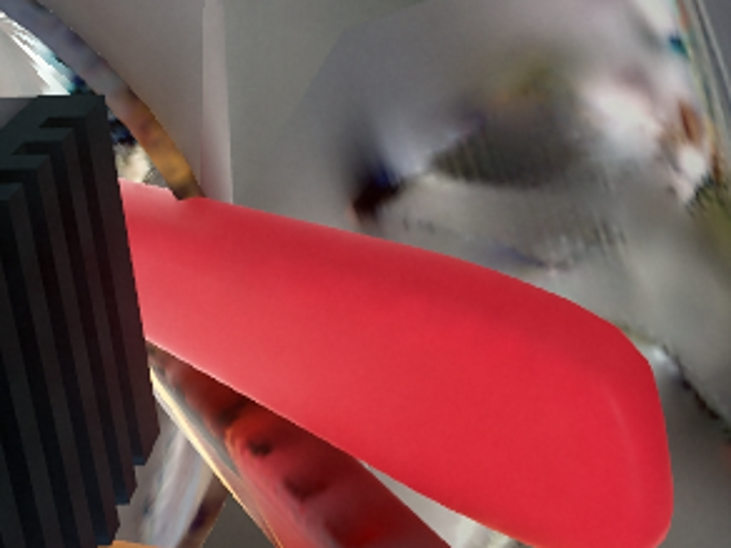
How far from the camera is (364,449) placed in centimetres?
8.4

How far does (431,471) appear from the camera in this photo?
7.7cm

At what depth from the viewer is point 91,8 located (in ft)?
0.349

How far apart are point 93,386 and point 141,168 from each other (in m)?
0.148

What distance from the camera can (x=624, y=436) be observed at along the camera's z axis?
63 mm

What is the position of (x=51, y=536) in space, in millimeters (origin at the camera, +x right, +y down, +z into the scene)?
(-16, 13, 62)

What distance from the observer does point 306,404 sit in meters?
0.088

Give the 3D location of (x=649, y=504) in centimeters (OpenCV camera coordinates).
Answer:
(1.6, 1.3, 6.5)

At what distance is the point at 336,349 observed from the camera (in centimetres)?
8.0

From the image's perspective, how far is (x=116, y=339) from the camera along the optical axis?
0.245 feet

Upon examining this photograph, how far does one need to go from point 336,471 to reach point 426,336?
2.2 cm

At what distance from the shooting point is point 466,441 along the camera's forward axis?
0.238 feet

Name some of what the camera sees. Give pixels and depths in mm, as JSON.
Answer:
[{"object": "red handled spoon", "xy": [549, 431], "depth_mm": 66}]
